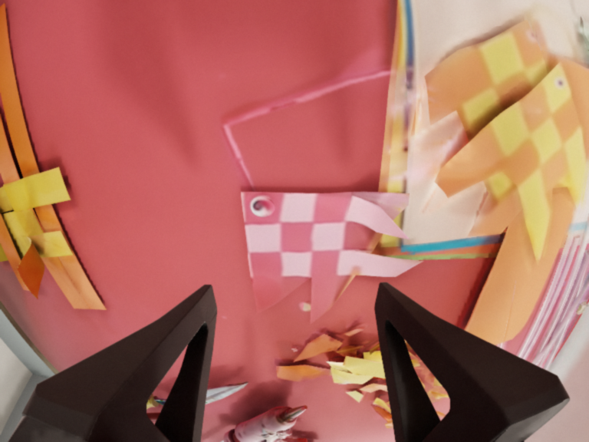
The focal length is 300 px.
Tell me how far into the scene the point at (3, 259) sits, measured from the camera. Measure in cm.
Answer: 15.9 cm.
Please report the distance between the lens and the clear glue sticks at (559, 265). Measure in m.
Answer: 0.159 m.
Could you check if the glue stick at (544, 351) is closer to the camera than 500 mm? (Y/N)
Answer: Y.
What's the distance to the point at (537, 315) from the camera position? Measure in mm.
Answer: 185 mm.
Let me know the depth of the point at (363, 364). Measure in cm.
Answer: 18.2 cm.
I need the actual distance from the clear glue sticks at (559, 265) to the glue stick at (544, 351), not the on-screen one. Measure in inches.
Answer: 4.5 in.
